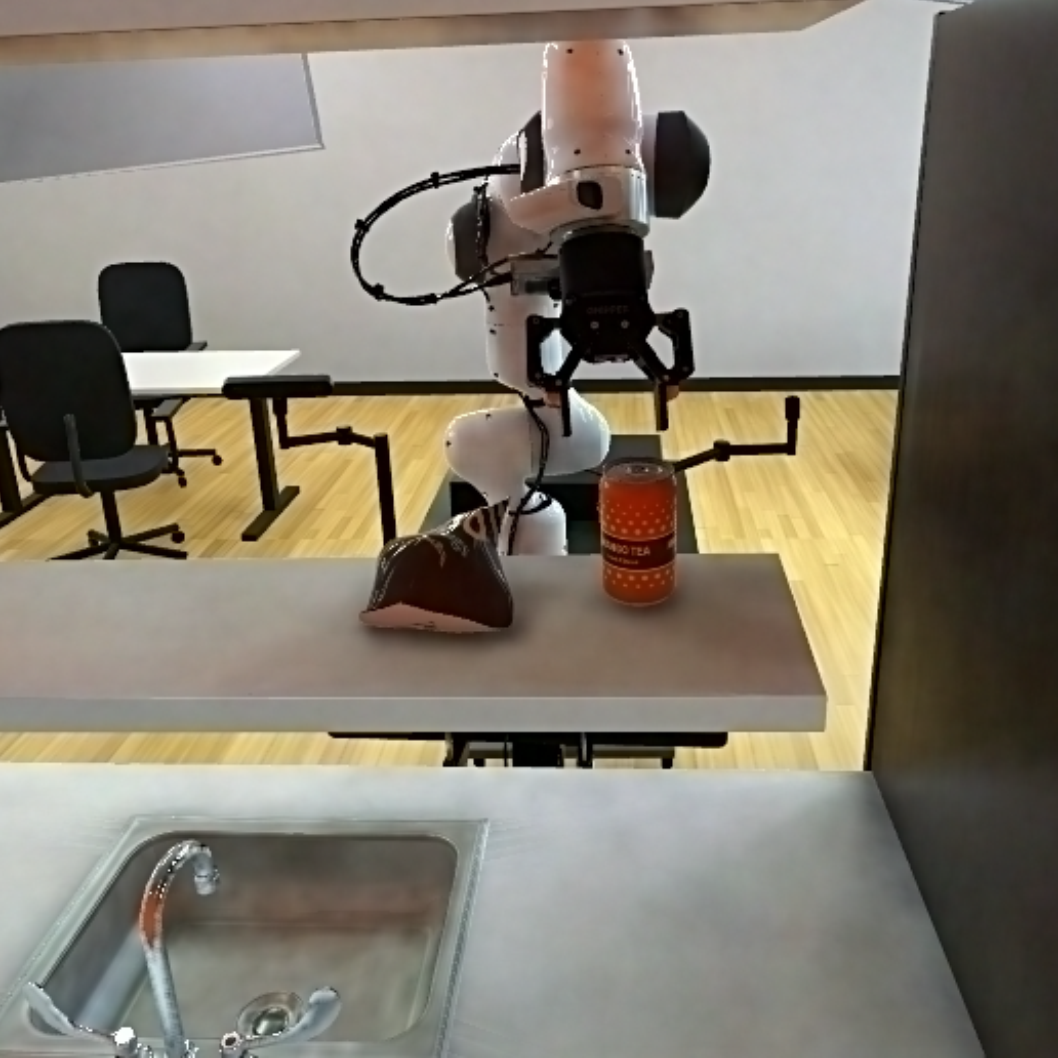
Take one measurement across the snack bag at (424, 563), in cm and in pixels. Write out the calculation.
Real size ≈ 9.6 cm
Endpoints: (375, 563), (499, 563)
Apparent size = 499 - 375 = 124 px
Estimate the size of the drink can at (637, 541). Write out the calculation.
Real size ≈ 11.5 cm
Endpoints: (637, 455), (637, 606)
Apparent size = 606 - 455 = 151 px
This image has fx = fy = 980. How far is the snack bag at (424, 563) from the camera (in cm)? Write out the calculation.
Depth = focal length × real size / apparent size = 980 × 9.6 / 124 = 75.9 cm
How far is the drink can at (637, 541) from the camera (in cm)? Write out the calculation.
Depth = focal length × real size / apparent size = 980 × 11.5 / 151 = 74.6 cm
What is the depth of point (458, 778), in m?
1.377
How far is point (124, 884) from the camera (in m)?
1.224
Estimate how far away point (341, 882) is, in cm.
129.0
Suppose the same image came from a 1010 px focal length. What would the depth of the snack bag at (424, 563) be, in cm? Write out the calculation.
Depth = focal length × real size / apparent size = 1010 × 9.6 / 124 = 78.2 cm
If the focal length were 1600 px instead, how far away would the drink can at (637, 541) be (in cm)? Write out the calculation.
Depth = focal length × real size / apparent size = 1600 × 11.5 / 151 = 121.9 cm
